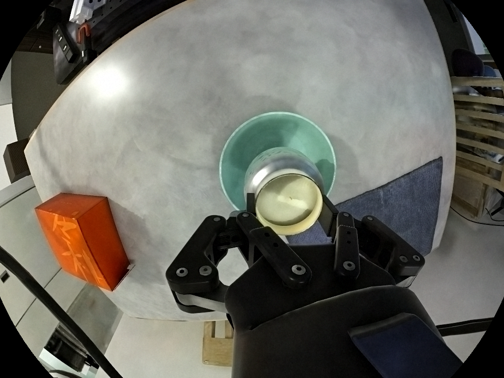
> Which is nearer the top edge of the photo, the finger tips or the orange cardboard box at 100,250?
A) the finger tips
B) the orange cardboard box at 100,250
A
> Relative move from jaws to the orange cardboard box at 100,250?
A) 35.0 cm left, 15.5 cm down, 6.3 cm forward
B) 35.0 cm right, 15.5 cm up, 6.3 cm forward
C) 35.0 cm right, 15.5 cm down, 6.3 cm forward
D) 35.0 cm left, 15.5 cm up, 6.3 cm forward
A
